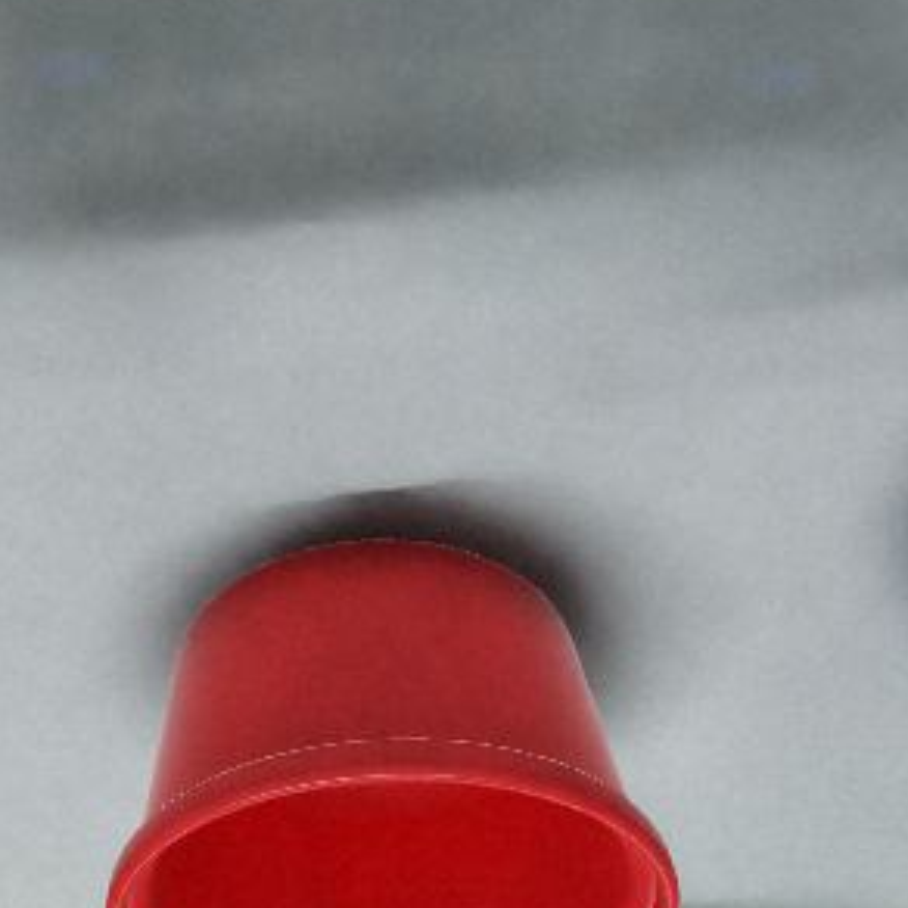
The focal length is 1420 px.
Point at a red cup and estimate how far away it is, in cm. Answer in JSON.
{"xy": [436, 732], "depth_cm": 16.0}
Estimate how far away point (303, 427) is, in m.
0.174
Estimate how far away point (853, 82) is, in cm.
14.3
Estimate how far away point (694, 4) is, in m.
0.138
